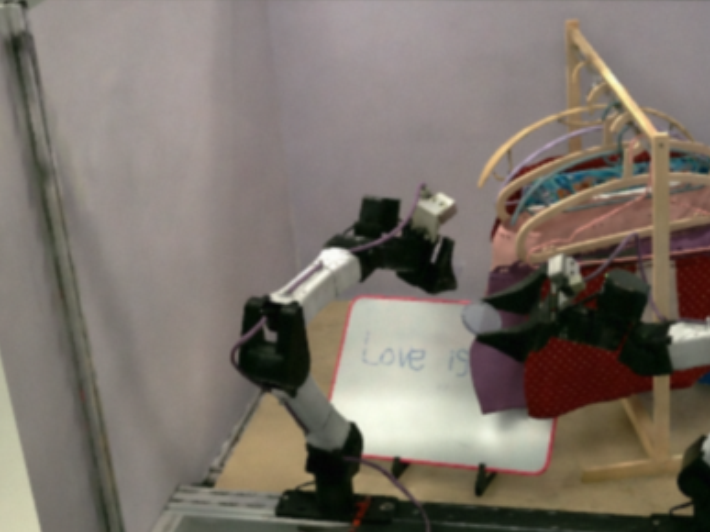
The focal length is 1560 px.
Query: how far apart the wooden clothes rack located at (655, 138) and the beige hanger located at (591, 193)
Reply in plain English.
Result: Around 0.7ft.
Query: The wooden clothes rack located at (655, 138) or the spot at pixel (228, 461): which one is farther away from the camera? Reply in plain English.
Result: The spot at pixel (228, 461) is further.
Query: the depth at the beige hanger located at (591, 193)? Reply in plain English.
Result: Close to 8.3ft.
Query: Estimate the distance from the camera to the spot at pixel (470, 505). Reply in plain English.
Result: The depth is 8.4ft.
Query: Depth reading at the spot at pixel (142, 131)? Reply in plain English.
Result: Maybe 8.2ft.
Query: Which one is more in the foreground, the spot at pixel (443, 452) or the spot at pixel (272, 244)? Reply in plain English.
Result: The spot at pixel (443, 452), by the look of it.
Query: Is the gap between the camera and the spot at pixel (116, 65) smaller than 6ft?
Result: no
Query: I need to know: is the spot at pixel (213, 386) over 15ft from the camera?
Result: no
